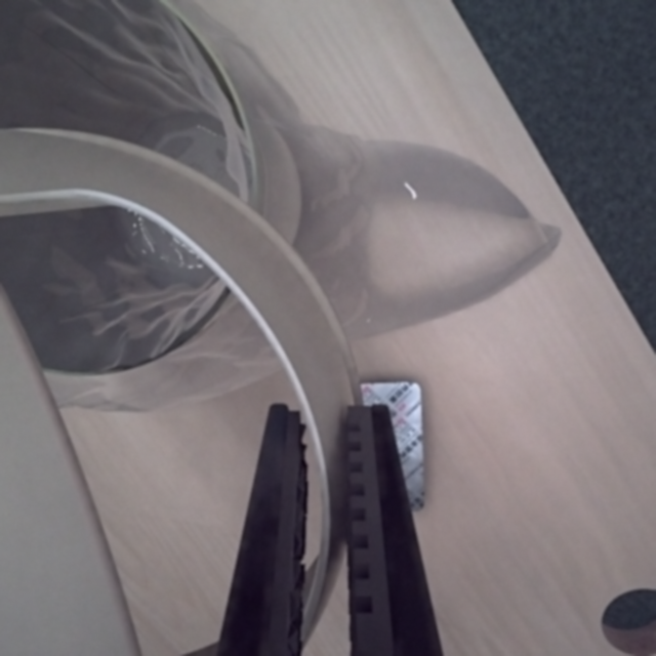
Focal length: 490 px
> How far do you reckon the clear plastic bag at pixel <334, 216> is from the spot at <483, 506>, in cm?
Roughly 21.1 cm in a straight line.
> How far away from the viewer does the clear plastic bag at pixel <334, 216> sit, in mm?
Close to 212 mm.
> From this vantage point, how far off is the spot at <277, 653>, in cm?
Approximately 5.6 cm.
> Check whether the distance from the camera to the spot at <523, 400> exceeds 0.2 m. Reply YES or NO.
YES
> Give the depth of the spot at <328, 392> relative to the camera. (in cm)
About 8.3 cm.
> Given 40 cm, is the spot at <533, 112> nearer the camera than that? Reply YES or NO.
NO
